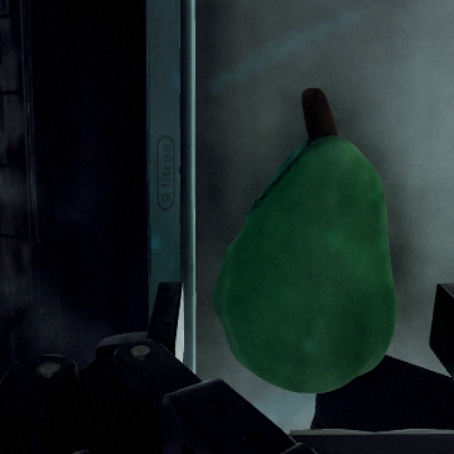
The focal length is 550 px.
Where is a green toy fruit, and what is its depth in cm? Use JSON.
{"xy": [293, 250], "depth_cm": 16.3}
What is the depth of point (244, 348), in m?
0.168
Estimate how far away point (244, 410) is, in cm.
9.2
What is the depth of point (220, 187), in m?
0.240
